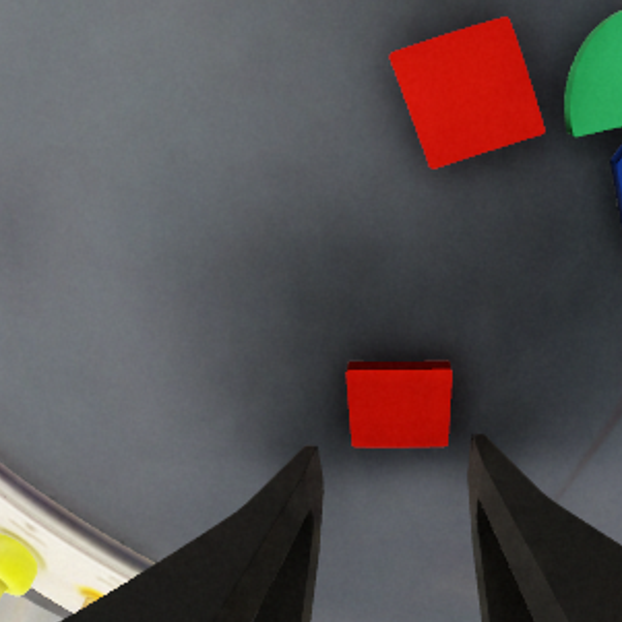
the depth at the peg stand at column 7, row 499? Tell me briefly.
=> 16.1 cm from the camera.
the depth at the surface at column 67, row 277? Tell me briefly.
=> 12.5 cm from the camera.
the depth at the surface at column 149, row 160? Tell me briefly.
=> 10.7 cm from the camera.
